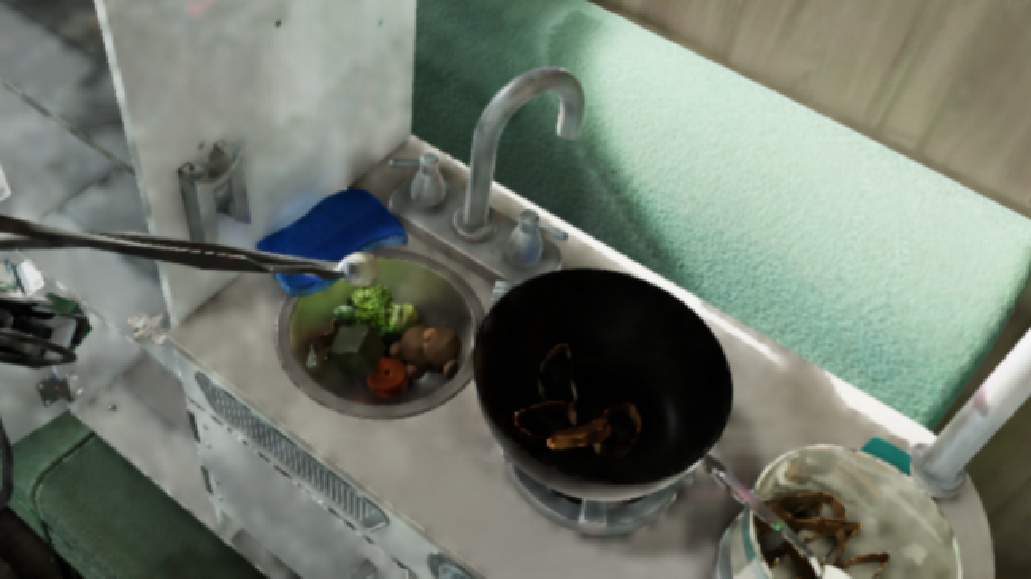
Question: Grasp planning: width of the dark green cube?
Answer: Approximately 4.7 centimeters

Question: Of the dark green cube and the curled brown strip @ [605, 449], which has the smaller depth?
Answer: The curled brown strip

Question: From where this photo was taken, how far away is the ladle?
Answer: Approximately 59.7 centimeters

